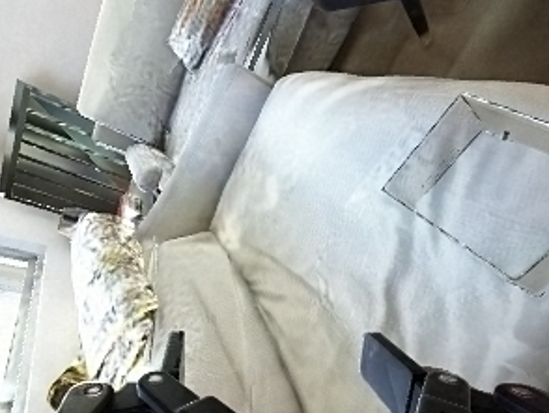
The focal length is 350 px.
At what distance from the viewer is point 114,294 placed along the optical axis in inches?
32.58

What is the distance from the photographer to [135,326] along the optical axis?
0.753 m

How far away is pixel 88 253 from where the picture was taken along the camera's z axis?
95.9 centimetres

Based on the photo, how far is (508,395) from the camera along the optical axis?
113mm

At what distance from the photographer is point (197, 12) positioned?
1.460 metres

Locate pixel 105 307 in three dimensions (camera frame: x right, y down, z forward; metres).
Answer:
(-0.475, 0.287, 0.822)

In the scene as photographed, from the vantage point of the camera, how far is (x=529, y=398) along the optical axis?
0.367ft

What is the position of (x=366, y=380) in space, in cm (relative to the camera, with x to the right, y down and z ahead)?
(3.6, 8.0, 15.2)

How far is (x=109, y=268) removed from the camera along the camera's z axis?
883 mm

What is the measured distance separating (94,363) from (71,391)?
0.853 m

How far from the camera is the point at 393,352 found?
13.9cm

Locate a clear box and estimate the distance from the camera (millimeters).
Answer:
(529, 210), 431 millimeters
